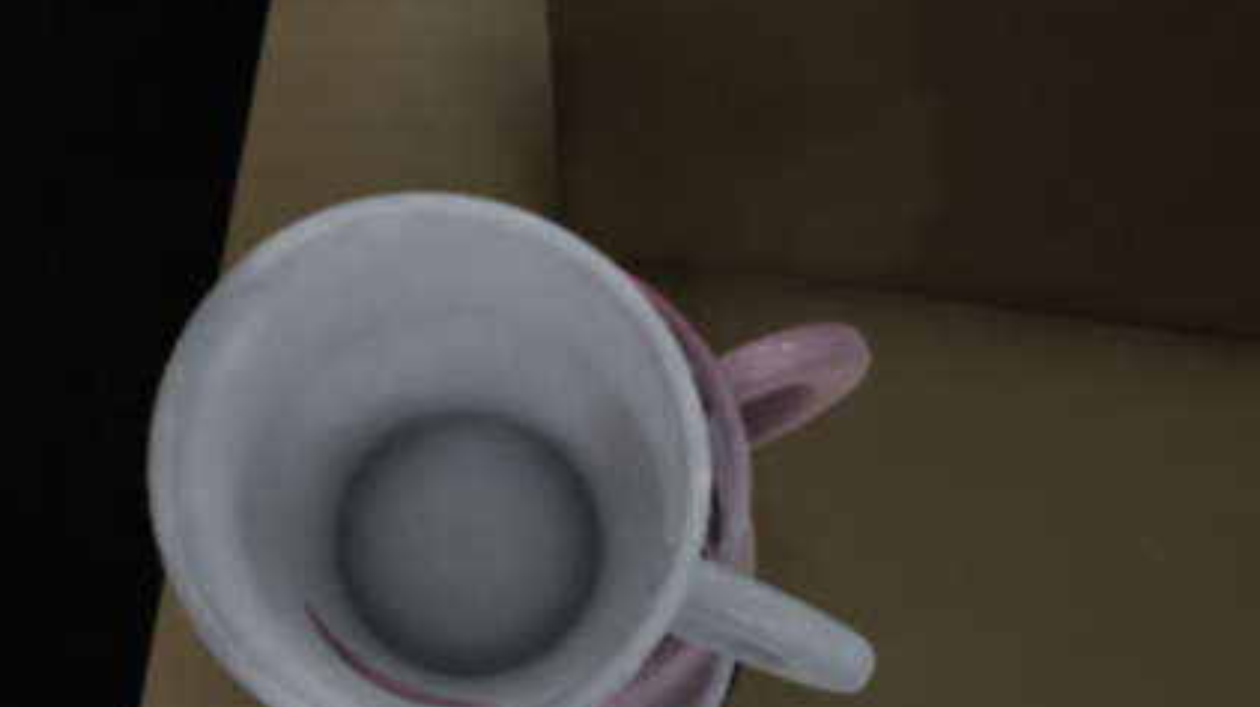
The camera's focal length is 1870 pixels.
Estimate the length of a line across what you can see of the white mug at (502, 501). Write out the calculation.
Physical size ≈ 6.0 cm
Endpoints: (231, 674), (693, 381)
Apparent size = sqrt((693 - 231)^2 + (674 - 381)^2) = 547 px
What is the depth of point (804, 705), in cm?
44.8
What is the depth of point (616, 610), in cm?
24.7
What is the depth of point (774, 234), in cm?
45.3
